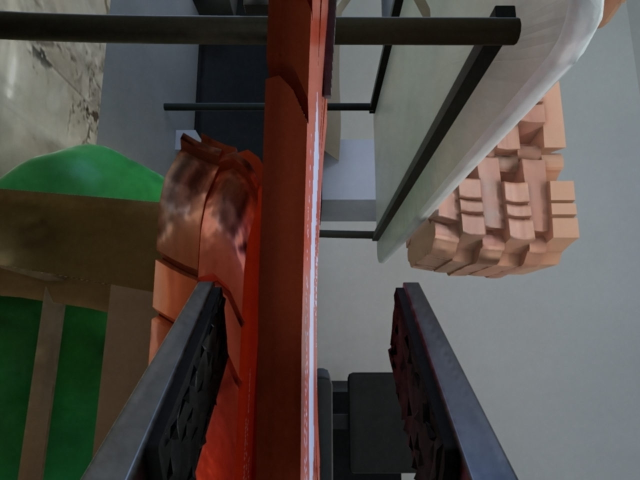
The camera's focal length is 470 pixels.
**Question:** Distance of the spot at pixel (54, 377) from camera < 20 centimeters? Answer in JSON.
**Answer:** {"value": false}

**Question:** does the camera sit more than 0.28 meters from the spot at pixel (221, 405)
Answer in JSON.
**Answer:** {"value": false}

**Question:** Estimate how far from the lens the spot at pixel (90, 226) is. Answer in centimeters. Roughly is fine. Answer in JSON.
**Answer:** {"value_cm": 29}

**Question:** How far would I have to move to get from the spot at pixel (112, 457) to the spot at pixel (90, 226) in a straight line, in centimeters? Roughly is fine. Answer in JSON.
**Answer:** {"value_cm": 24}

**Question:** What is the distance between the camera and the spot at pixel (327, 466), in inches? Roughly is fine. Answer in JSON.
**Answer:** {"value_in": 64}

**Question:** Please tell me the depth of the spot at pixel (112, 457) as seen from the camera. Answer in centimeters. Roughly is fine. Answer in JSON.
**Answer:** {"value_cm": 7}

